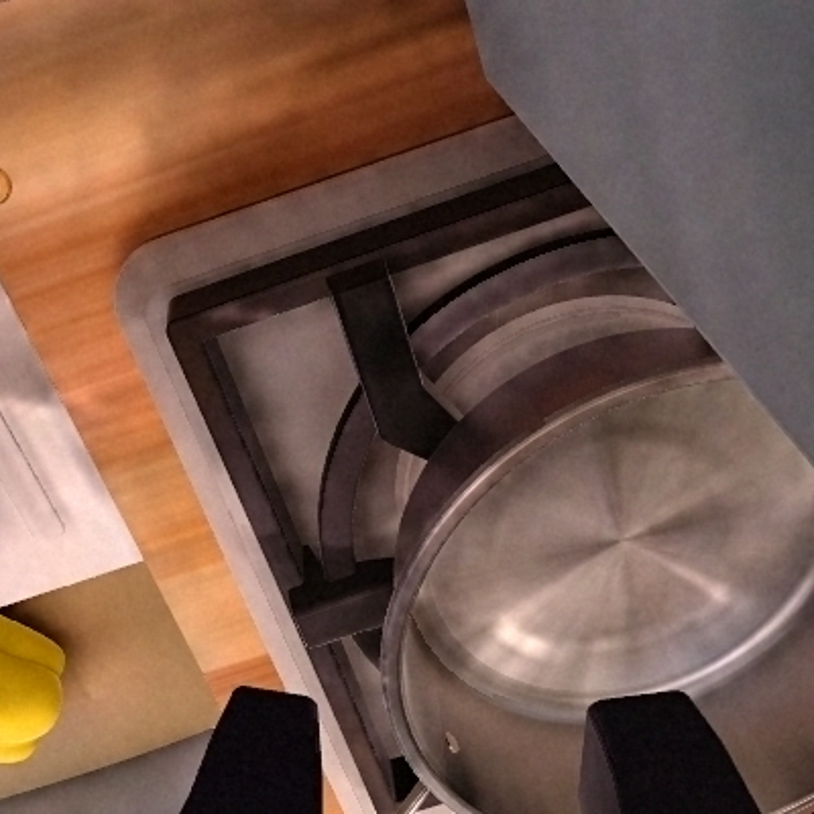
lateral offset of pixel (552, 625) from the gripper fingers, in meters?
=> right by 0.03
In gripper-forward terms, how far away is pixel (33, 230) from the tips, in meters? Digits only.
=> 0.08
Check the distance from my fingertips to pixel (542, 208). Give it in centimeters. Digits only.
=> 8
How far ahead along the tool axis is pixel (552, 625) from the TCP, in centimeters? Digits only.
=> 5
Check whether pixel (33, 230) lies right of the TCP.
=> No.
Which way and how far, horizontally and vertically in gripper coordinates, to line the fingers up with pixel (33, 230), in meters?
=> left by 0.07; up by 0.05
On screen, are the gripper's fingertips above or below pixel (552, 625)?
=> Below.
